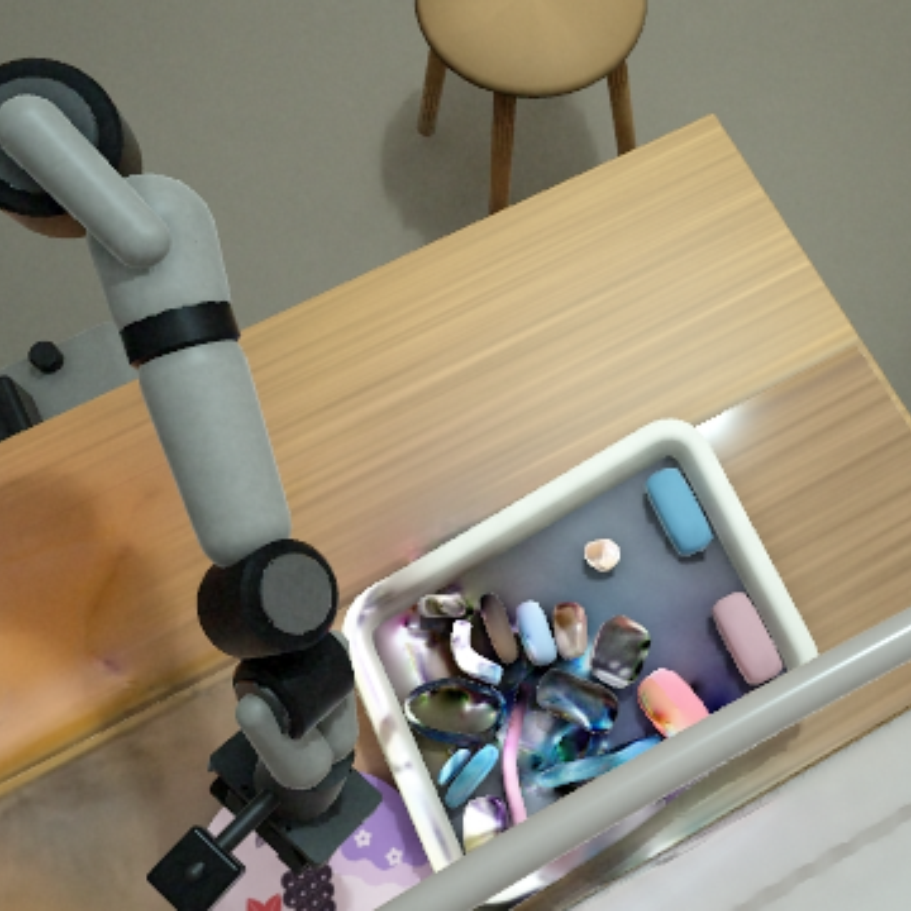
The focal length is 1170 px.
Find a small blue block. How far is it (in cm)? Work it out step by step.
Pixel: (671, 499)
Edge pixels: (658, 470), (698, 551)
Apparent span = √((698 − 658)² + (551 − 470)²) = 90 px
Actual span ≈ 7.3 cm
Depth = focal length × actual span / apparent span = 1170 × 7.3 / 90 = 94.9 cm
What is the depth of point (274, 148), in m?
1.988
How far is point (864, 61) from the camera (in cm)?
209.0
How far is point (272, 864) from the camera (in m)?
0.896
